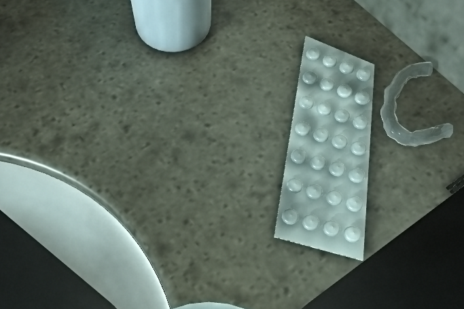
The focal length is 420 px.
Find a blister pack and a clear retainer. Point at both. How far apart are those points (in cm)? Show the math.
Blister pack: at (327, 215), depth ≈ 24.5 cm
Clear retainer: at (388, 113), depth ≈ 26.4 cm
Offset in the image plane ≈ 7.8 cm
Depth offset = 26.4 - 24.5 = 1.9 cm
Straight-line distance = √(offset in the image plane² + depth offset²) = √(7.8² + 1.9²) = 8.0 cm
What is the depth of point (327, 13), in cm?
30.7
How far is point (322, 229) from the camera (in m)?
0.24
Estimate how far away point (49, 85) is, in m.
0.28
